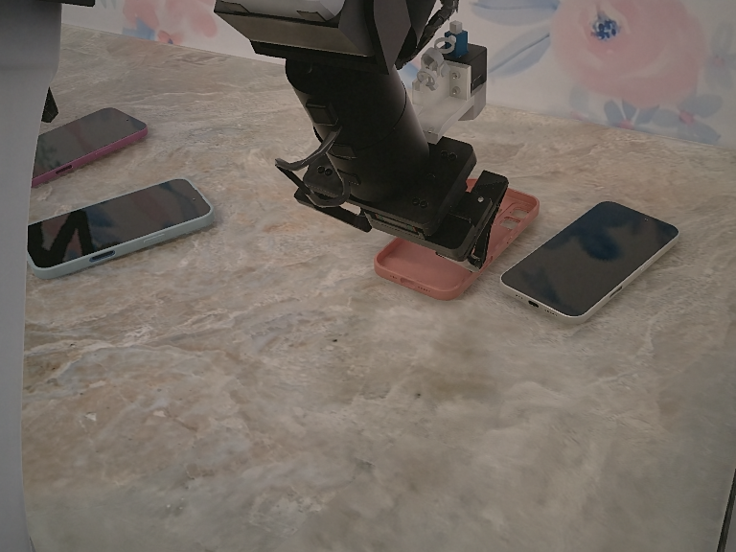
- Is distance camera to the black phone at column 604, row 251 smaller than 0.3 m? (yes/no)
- no
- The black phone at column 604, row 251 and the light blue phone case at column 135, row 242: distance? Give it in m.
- about 0.363 m
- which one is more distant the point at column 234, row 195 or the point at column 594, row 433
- the point at column 234, row 195
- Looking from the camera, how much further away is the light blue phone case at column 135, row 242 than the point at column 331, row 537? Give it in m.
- about 0.217 m
